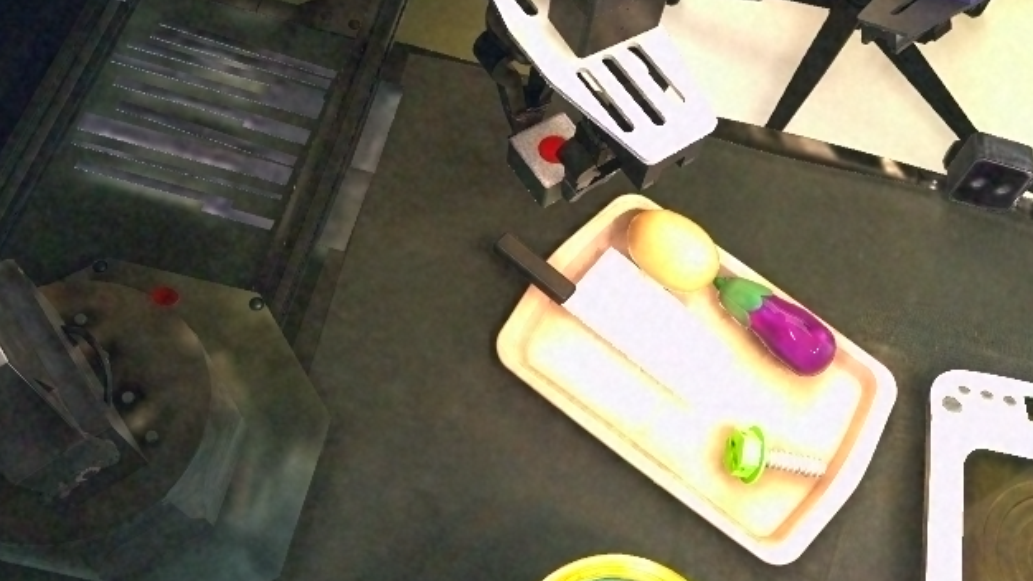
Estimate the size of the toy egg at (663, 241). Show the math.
Physical size ≈ 6.2 cm
Opposite edges: (637, 214), (707, 285)
Size in pixels = √((707 − 637)² + (285 − 214)²) = 100 px
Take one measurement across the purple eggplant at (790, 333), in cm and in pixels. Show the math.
Physical size ≈ 8.2 cm
Opposite edges: (726, 279), (829, 366)
Size in pixels = √((829 − 726)² + (366 − 279)²) = 135 px
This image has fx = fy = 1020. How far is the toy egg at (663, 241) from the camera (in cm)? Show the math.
Distance = focal length × physical size / size in pixels = 1020 × 6.2 / 100 = 63.2 cm
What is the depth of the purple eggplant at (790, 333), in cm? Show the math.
Distance = focal length × physical size / size in pixels = 1020 × 8.2 / 135 = 62.0 cm
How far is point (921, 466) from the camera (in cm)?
62.7
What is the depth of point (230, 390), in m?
0.546
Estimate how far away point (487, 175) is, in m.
0.667
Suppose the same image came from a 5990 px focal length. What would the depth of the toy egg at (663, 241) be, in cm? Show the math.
Distance = focal length × physical size / size in pixels = 5990 × 6.2 / 100 = 371.4 cm
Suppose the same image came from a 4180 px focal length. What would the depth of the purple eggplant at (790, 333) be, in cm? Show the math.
Distance = focal length × physical size / size in pixels = 4180 × 8.2 / 135 = 253.9 cm
